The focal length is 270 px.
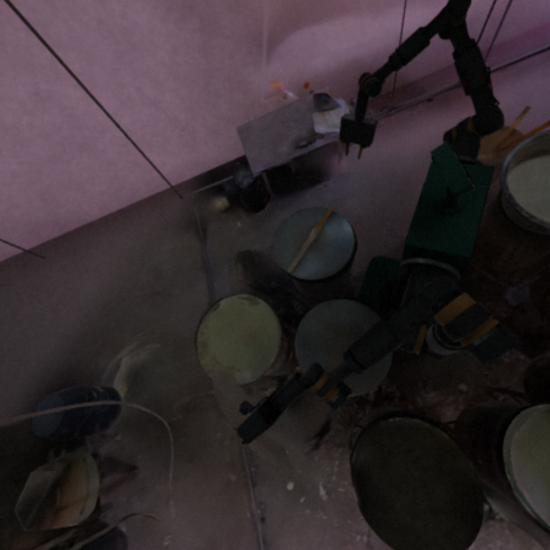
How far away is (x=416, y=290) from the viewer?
31.55 inches

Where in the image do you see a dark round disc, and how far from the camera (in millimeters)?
(407,513), 915 millimeters

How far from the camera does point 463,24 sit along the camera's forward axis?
34.79 inches

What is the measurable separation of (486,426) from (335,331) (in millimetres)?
678

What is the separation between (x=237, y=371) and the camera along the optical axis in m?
1.22

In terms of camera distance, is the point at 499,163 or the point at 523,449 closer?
the point at 523,449

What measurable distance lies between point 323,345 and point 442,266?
0.58 meters

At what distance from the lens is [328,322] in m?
1.19

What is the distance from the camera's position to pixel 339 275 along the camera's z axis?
1.29 metres

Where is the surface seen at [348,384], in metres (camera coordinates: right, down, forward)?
(0.295, 0.438, 1.102)

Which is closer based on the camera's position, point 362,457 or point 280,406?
point 280,406

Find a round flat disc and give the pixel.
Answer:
(319, 264)

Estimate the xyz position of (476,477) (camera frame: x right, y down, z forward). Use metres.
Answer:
(0.665, 0.668, 0.908)

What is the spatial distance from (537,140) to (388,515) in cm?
180.1

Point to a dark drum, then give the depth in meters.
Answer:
[489,427], 1.051 meters

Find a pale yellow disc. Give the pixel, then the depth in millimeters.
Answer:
(236,322), 1302 millimeters

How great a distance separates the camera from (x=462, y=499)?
89.4 cm

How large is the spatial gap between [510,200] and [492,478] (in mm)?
1188

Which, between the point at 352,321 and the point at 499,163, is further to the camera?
the point at 499,163

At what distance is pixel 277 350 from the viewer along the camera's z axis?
1.21 m

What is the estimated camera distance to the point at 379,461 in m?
0.98
